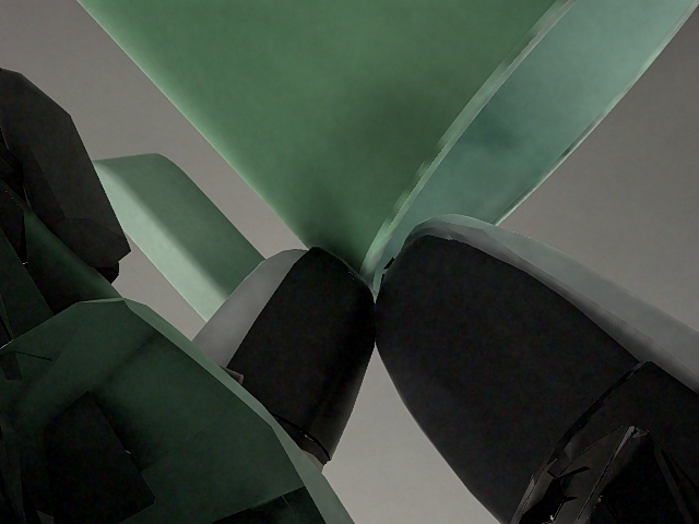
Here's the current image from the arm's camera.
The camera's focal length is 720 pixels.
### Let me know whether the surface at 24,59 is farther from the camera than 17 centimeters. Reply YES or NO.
YES

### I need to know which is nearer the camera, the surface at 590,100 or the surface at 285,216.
The surface at 285,216

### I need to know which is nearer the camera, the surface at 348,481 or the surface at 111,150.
The surface at 111,150

